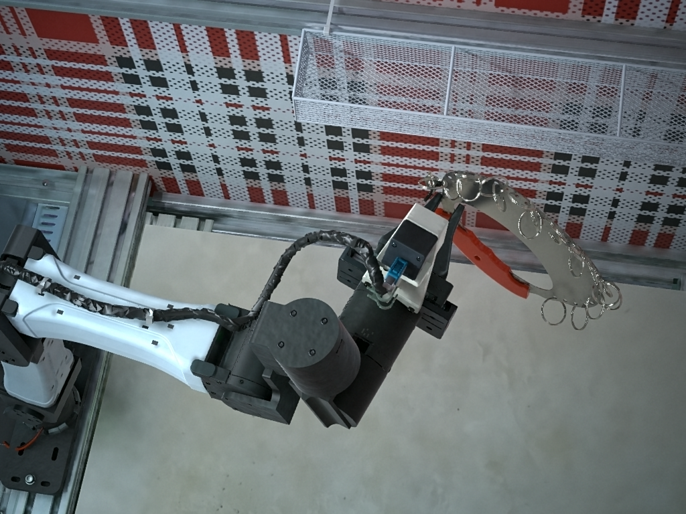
Q: How far from the camera would you say the keyring at (562, 255) is? In m, please. Digits only.
A: 1.09
Q: How far from the camera would you say the spot at pixel (255, 343) is? In m, please. Digits only.
A: 1.00
Q: How far from the camera would you say the spot at pixel (4, 110) is? In m, please. Digits only.
A: 1.59
Q: How far from the camera would you say the spot at pixel (235, 243) is? In m, please. Digits only.
A: 1.64
Q: How far from the camera would you say the spot at pixel (196, 69) is? In m, please. Digits only.
A: 1.44
Q: How far from the camera would you say the spot at pixel (248, 463) is? In m, please. Digits only.
A: 1.53
Q: What is the depth value of the spot at pixel (164, 24)? In m, please. Digits only.
A: 1.36
Q: What's the distance between the spot at pixel (196, 69) and the keyring at (562, 255)? In m, please. Digits only.
A: 0.52
